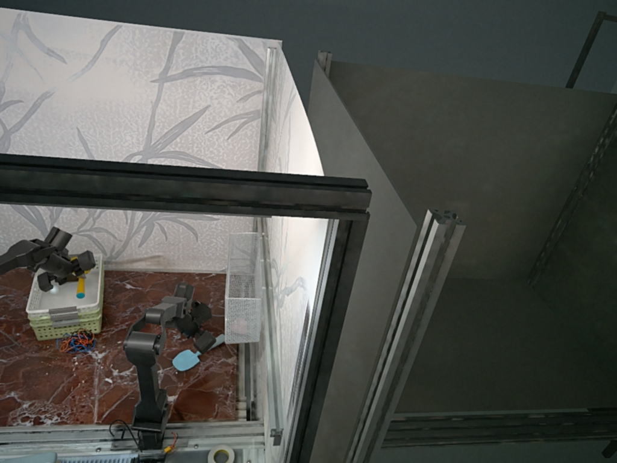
Is the light blue scoop near x=181, y=363 nearer the camera than the spot at x=508, y=266 is?
[A] No
[B] Yes
B
Depth of the green basket near x=96, y=312 from the viewer?
[A] 3.1m
[B] 1.5m
[C] 6.5m
B
Tell me which of the spot at x=9, y=251 and the spot at x=552, y=371 is more distant from the lens.
[A] the spot at x=9, y=251
[B] the spot at x=552, y=371
B
Quick one: the spot at x=409, y=72 or the spot at x=152, y=444, which is farther out from the camera?
[A] the spot at x=152, y=444
[B] the spot at x=409, y=72
B
Please estimate how far the white mesh basket near x=257, y=272 lies from the spot at x=9, y=251.
[A] 6.9m
[B] 3.2m
[C] 1.5m
[D] 0.7m
D
What distance separates the spot at x=601, y=306 from the light blue scoop near x=181, y=363?
[A] 1.1m
[B] 1.6m
B
From the camera, how far is the white mesh basket near x=257, y=272?
[A] 3.3m
[B] 1.5m
[C] 7.1m
B
How far away from the viewer does the spot at x=601, y=306 sit?
[A] 3.4m
[B] 1.8m
B
